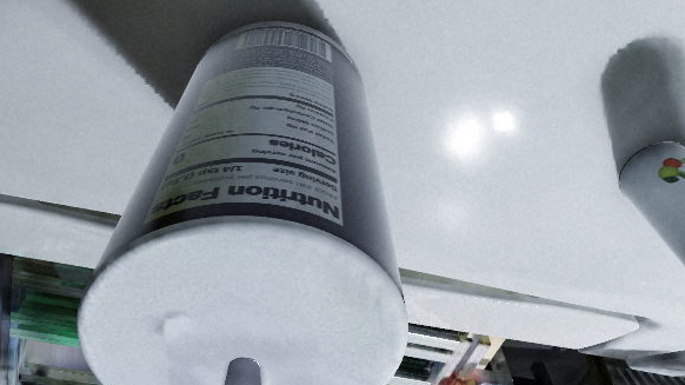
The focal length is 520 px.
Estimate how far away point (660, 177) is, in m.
0.261
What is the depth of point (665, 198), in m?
0.253
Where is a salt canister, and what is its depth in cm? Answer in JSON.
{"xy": [227, 316], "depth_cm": 13.0}
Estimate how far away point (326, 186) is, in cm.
13.6
